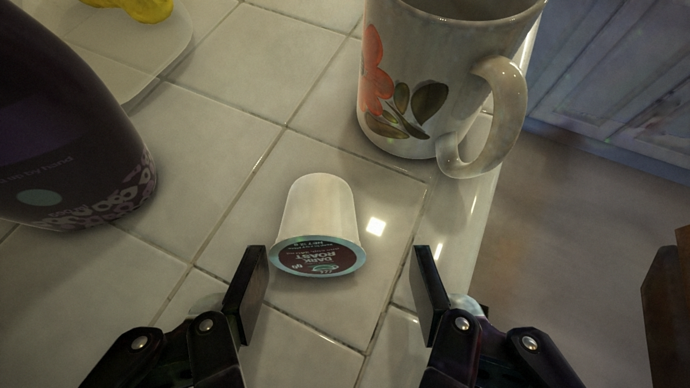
**Depth of the white mug near 435,106 from the viewer?**
159 millimeters

**Which has the larger depth value, the surface at 368,59 or the coffee pod near 307,244?**
the surface at 368,59

**closer one? the surface at 167,126 / the surface at 569,352**
the surface at 167,126

**Compute the depth of the surface at 303,71 in camera coordinates.**
245 millimeters

**hey which is further back, the surface at 168,168 or the surface at 651,161**
the surface at 651,161

